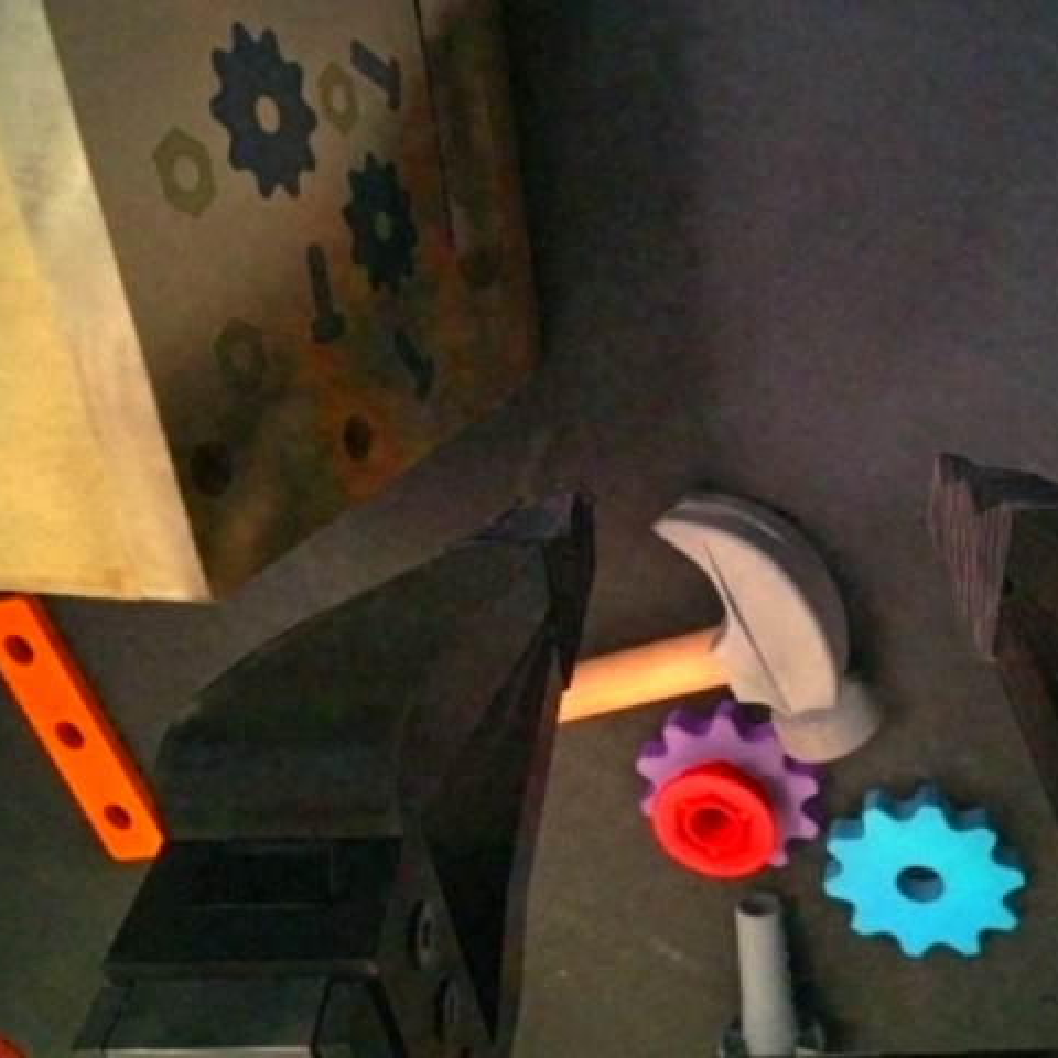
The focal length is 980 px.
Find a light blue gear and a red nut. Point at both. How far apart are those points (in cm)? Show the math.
Light blue gear: pixel (948, 913), depth ≈ 27.3 cm
Red nut: pixel (684, 818), depth ≈ 26.9 cm
Gap in the image plane ≈ 7.9 cm
Depth gap = 27.3 − 26.9 = 0.4 cm
Straight-line distance = √(gap in the image plane² + depth gap²) = √(7.9² + 0.4²) = 7.9 cm
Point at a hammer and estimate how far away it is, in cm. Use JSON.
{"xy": [770, 598], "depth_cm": 23.0}
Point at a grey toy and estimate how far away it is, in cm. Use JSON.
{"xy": [770, 979], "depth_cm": 29.0}
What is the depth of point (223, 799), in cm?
7.5
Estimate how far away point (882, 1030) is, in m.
0.310
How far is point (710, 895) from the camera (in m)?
0.308
